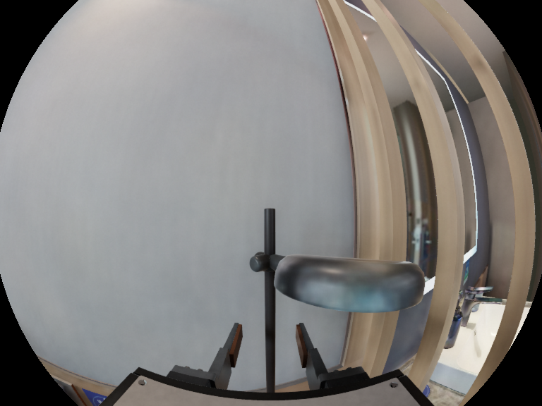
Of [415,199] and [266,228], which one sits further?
[415,199]

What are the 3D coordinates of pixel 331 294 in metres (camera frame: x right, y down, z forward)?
(0.025, 0.038, 0.071)

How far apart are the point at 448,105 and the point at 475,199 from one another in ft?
1.58

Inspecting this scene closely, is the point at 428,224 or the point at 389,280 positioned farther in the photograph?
the point at 428,224

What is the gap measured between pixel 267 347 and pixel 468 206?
36.70 inches

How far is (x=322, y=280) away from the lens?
0.249 ft

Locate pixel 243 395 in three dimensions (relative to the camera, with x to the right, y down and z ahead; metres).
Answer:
(-0.012, 0.088, 0.056)

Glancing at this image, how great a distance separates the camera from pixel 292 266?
92 millimetres

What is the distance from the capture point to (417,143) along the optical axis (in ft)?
1.22

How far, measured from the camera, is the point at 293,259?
99 millimetres

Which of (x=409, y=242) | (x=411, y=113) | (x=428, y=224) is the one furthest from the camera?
(x=411, y=113)

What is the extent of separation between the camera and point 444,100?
540 mm

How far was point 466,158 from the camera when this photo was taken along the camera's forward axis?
0.56 metres

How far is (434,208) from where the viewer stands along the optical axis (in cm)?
37.5

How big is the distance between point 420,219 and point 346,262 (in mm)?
407

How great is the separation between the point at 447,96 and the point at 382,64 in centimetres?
66.8

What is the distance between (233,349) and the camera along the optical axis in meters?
0.11
